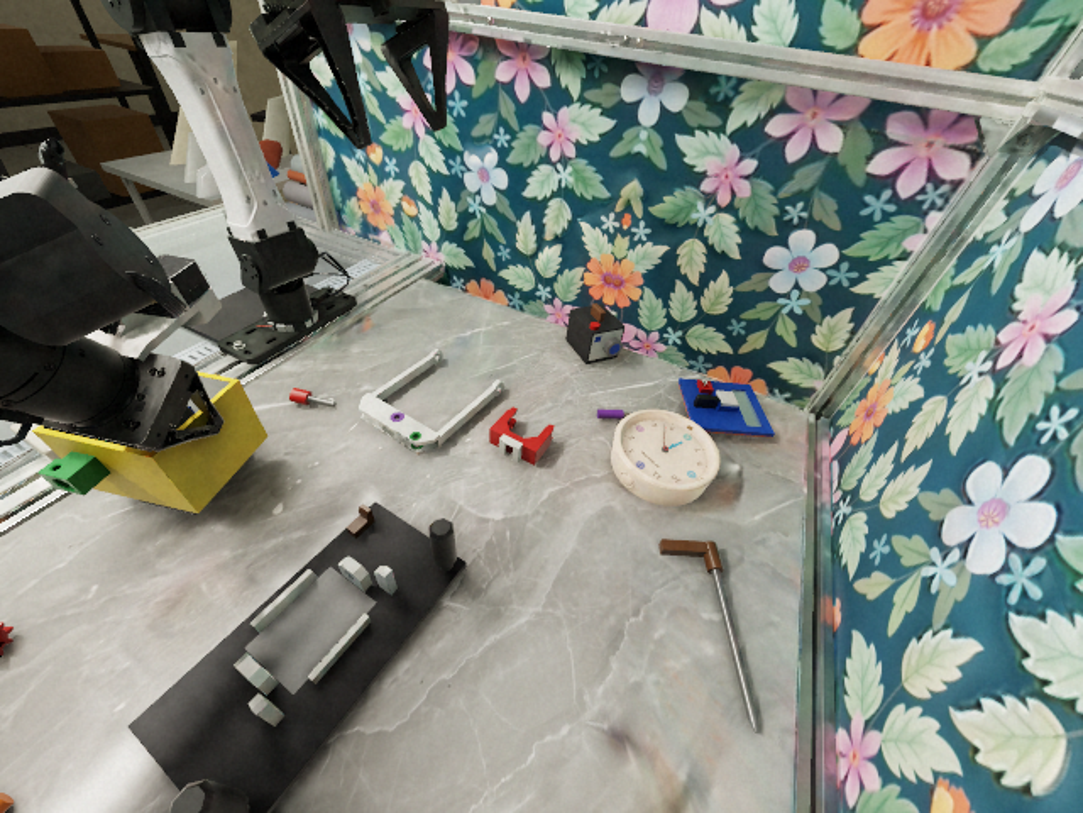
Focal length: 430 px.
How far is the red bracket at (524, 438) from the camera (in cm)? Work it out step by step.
Real size ≈ 7.1 cm
Edges: (494, 424), (546, 448)
Size in the image = √((546 - 494)² + (448 - 424)²) = 57 px
Distance = focal length · real size / size in the image = 430 · 7.1 / 57 = 53.6 cm
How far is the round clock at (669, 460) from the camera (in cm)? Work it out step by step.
Real size ≈ 11.9 cm
Edges: (614, 433), (710, 481)
Size in the image = √((710 - 614)² + (481 - 433)²) = 107 px
Distance = focal length · real size / size in the image = 430 · 11.9 / 107 = 47.8 cm
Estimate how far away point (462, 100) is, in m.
0.67
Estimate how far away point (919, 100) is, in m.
0.43
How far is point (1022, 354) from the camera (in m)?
0.33
